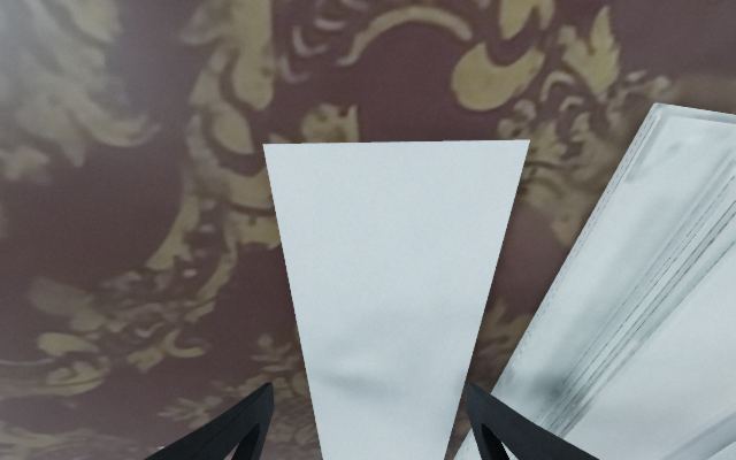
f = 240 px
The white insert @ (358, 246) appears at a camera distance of 9.5 cm.
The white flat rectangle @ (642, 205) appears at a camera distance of 8.9 cm.
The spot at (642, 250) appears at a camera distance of 9.8 cm.
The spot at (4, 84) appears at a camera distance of 6.8 cm.
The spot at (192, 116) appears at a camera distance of 7.4 cm.
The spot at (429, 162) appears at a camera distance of 8.2 cm.
